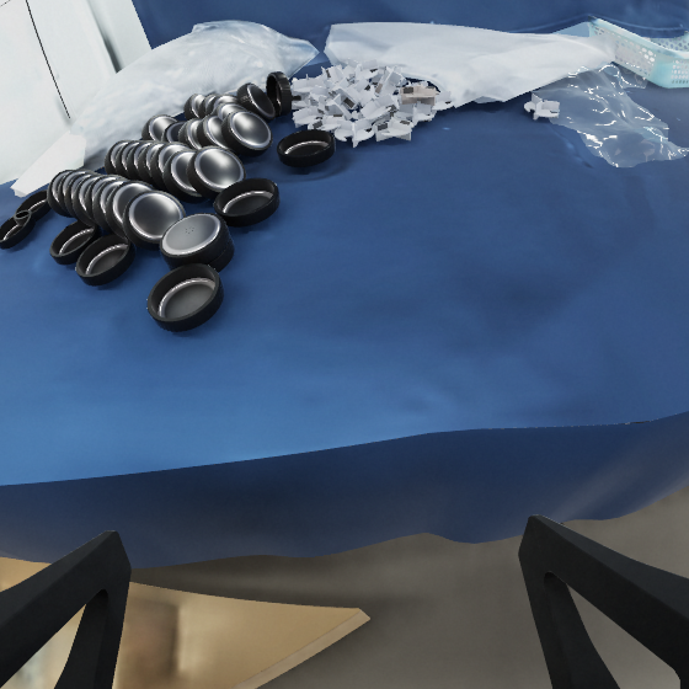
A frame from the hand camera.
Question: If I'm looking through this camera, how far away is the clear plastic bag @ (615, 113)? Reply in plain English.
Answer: From the viewpoint of this photo, the clear plastic bag @ (615, 113) is 44.4 cm away.

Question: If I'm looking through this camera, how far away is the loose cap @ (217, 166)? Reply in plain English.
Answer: From the viewpoint of this photo, the loose cap @ (217, 166) is 38.9 cm away.

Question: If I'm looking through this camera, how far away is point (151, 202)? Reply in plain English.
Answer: From the viewpoint of this photo, point (151, 202) is 36.1 cm away.

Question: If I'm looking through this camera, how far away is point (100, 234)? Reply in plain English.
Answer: From the viewpoint of this photo, point (100, 234) is 39.0 cm away.

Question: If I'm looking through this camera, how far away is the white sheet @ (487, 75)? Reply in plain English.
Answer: From the viewpoint of this photo, the white sheet @ (487, 75) is 44.5 cm away.

